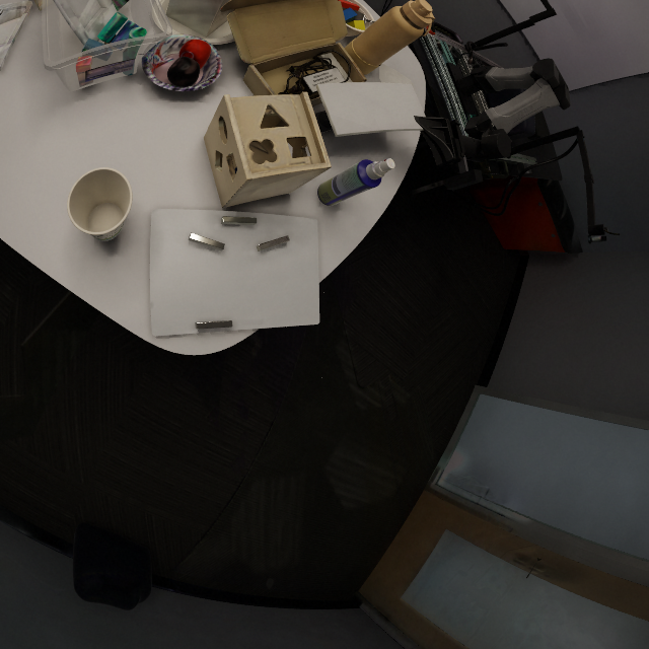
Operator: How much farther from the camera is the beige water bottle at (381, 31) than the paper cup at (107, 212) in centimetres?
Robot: 8.8
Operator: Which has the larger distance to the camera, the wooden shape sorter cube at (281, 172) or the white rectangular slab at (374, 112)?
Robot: white rectangular slab
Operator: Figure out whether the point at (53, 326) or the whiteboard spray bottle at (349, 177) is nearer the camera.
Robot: whiteboard spray bottle at (349, 177)
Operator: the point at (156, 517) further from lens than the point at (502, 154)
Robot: yes
